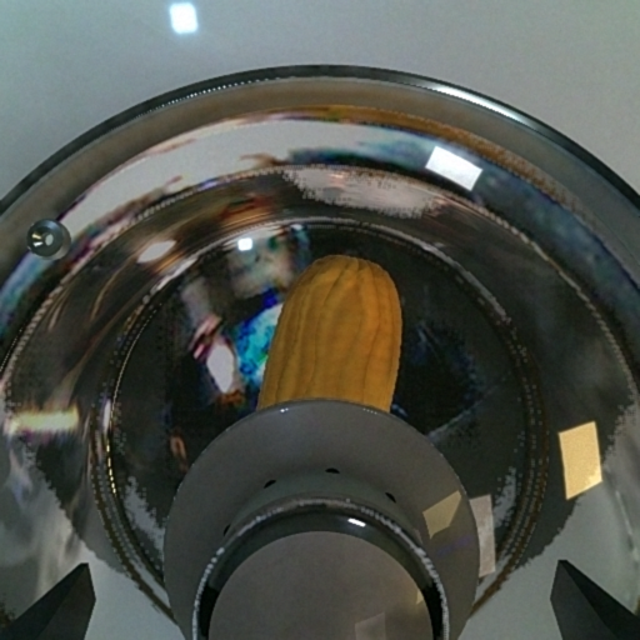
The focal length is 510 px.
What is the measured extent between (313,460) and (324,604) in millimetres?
31

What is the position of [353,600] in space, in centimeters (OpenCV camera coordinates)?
(0.5, 4.4, 8.1)

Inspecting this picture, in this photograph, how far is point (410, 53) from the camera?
0.932 ft

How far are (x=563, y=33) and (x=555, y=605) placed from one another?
29.7cm

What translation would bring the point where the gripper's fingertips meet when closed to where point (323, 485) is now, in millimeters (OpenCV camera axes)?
(0, -19, 0)

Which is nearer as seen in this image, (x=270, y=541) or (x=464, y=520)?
(x=270, y=541)

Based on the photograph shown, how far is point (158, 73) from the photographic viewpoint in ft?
0.935

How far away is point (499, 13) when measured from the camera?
0.931 ft

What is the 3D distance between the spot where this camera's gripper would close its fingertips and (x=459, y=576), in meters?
0.033

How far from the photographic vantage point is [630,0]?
0.929 ft

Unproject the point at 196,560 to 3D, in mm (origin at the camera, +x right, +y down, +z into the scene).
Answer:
(-26, 51, 109)

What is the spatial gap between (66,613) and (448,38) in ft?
1.005

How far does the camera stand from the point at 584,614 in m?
0.084

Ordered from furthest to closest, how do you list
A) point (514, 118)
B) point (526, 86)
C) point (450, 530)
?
1. point (526, 86)
2. point (514, 118)
3. point (450, 530)

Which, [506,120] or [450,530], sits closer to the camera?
[450,530]

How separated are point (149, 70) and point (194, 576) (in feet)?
0.884

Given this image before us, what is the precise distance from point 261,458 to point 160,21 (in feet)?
0.895

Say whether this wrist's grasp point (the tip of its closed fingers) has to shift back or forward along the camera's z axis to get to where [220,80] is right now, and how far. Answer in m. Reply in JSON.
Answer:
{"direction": "forward", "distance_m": 0.039}

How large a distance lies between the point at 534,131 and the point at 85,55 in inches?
10.18

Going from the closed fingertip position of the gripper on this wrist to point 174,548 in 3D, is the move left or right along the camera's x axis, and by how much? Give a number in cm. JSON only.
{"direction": "left", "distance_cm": 3.2}

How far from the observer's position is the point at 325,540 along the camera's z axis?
8.3 cm

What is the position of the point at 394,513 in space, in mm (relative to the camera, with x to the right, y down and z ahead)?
(14, 36, 95)

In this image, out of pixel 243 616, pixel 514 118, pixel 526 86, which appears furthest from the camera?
pixel 526 86

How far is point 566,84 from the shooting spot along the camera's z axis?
28.4cm

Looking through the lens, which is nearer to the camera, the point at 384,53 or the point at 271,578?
the point at 271,578

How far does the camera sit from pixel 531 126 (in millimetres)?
134

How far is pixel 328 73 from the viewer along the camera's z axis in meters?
0.134
